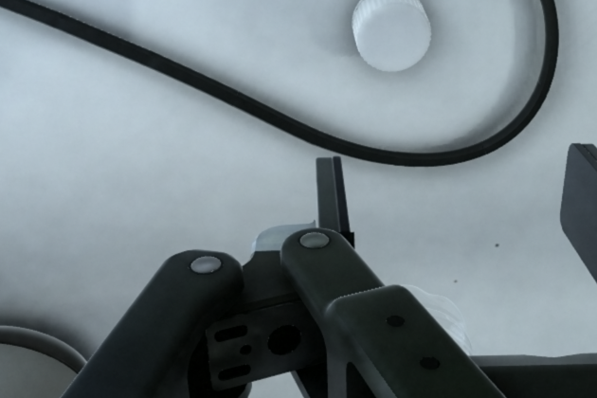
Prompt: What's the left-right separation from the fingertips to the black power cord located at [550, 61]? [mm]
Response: 58 millimetres to the right

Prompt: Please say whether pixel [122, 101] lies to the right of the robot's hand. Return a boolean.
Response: False

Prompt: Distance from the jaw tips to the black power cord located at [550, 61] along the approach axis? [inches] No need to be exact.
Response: 4 inches

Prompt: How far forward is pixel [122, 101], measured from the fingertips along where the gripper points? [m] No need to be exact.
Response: 0.12 metres

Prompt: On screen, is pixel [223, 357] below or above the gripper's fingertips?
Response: Below

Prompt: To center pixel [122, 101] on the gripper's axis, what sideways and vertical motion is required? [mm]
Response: 107 millimetres to the left and 22 millimetres down

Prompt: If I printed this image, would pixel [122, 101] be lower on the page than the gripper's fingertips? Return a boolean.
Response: False

